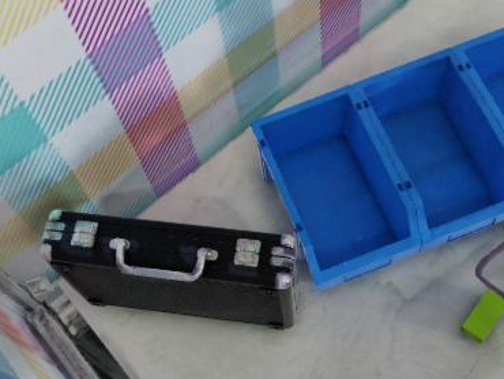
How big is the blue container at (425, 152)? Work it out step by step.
True span ~ 25.0 cm
Edges: (412, 61), (479, 230)
Span in the image = sqrt((479 - 412)**2 + (230 - 61)**2) = 182 px
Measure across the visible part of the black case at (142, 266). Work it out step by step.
True span ~ 30.6 cm
Edges: (40, 255), (299, 284)
Span in the image = sqrt((299 - 40)**2 + (284 - 255)**2) = 261 px
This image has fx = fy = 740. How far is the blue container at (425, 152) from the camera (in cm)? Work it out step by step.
Depth = focal length * true span / span in the image = 740 * 25.0 / 182 = 101.6 cm
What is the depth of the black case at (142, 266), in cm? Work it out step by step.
Depth = focal length * true span / span in the image = 740 * 30.6 / 261 = 86.8 cm
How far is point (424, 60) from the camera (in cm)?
103.8
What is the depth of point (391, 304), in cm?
101.9
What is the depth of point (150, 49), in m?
0.901
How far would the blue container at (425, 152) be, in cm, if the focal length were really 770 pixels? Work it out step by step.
Depth = focal length * true span / span in the image = 770 * 25.0 / 182 = 105.8 cm
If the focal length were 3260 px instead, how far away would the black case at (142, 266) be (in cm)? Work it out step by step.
Depth = focal length * true span / span in the image = 3260 * 30.6 / 261 = 382.2 cm
